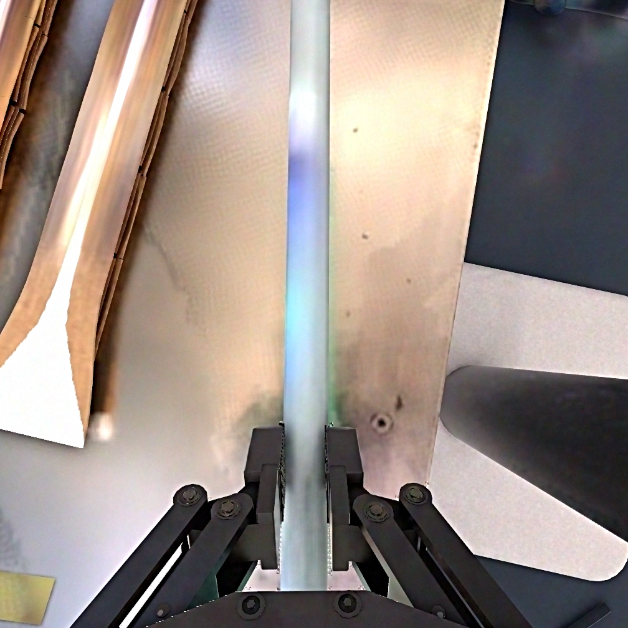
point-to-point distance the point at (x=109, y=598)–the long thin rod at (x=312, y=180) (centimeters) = 10.9
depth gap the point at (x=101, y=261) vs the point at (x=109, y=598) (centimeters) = 10.9
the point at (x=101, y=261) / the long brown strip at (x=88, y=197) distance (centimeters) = 2.9
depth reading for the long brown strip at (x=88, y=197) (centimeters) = 20.0
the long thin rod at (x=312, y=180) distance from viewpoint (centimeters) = 13.8
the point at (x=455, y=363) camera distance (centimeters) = 81.5
